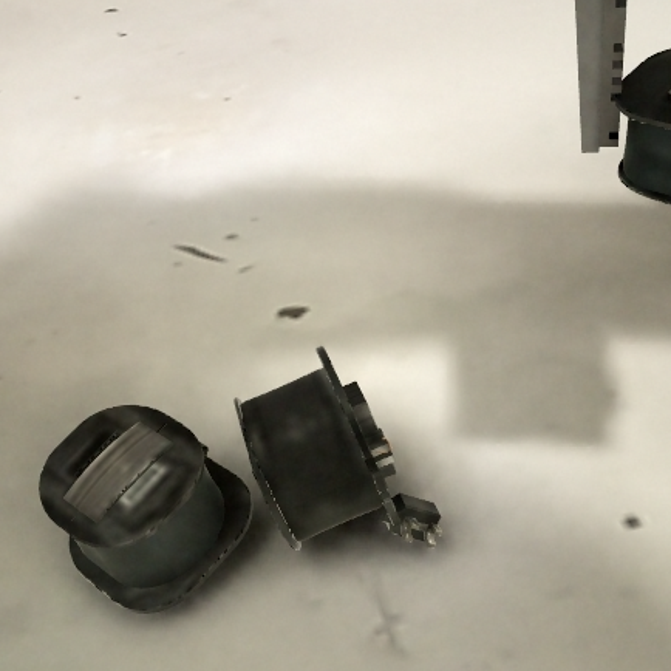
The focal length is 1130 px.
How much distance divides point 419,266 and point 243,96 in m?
0.11

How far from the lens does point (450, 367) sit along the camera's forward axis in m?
0.25

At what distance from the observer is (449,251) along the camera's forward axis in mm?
282

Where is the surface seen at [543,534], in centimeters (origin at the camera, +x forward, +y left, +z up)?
(21.0, -3.9, -3.7)

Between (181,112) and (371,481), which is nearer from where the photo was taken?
(371,481)

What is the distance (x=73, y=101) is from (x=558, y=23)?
0.16 meters

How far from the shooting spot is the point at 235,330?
0.27 m

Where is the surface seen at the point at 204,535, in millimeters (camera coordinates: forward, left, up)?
(202, 24, -36)

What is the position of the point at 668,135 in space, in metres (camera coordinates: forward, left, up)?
(0.229, -0.066, 0.039)

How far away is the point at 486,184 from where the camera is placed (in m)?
0.30

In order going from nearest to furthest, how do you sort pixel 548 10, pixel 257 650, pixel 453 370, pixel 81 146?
pixel 257 650 < pixel 453 370 < pixel 81 146 < pixel 548 10

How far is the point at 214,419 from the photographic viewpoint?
242mm

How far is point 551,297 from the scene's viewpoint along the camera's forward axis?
26.4 cm

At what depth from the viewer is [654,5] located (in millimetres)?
378

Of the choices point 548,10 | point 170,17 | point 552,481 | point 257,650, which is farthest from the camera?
point 170,17

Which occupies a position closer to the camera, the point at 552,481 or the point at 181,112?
the point at 552,481

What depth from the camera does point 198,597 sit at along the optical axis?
205 mm

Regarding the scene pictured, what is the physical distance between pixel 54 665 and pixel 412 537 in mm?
68

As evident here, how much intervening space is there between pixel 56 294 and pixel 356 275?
7.6 centimetres

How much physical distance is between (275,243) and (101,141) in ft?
0.28

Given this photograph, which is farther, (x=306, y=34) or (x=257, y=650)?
(x=306, y=34)

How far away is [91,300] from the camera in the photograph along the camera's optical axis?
0.920 ft

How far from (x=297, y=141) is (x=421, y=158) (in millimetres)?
38
